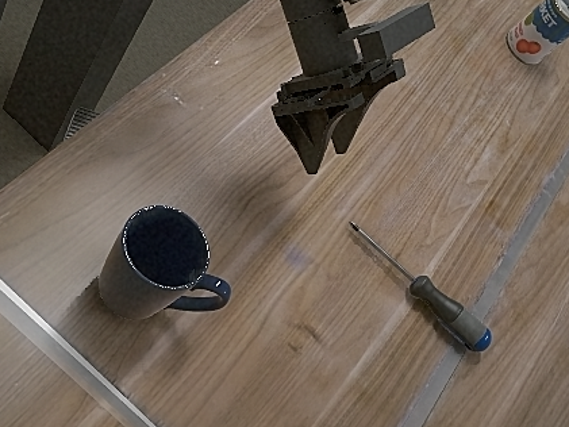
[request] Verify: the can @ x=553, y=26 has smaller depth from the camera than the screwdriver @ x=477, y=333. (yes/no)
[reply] No.
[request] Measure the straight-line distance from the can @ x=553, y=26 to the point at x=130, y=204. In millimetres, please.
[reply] 712 millimeters.
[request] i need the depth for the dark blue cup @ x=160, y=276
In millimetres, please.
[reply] 867 millimeters.
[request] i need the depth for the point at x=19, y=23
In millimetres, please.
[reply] 2051 millimeters.
